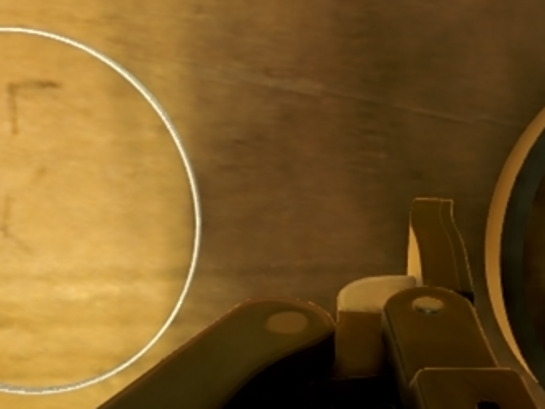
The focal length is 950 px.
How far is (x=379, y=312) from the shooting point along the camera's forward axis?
13.3 cm

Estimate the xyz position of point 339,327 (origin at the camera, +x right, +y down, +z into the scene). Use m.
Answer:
(0.009, 0.017, 0.128)

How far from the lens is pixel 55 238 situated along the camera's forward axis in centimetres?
20.7

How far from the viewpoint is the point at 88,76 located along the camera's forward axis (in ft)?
0.66

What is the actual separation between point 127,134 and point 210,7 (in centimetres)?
3.1

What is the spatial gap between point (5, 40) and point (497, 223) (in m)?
0.11

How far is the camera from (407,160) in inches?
7.63

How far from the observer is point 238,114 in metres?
0.20

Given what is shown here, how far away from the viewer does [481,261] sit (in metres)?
0.20

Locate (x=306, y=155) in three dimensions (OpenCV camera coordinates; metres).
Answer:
(0.007, -0.010, 0.197)

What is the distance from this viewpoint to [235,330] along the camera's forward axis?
0.379ft

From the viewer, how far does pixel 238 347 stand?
0.11 m

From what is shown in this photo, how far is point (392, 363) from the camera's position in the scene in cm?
11.5

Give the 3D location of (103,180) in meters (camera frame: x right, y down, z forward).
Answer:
(-0.036, -0.005, 0.203)
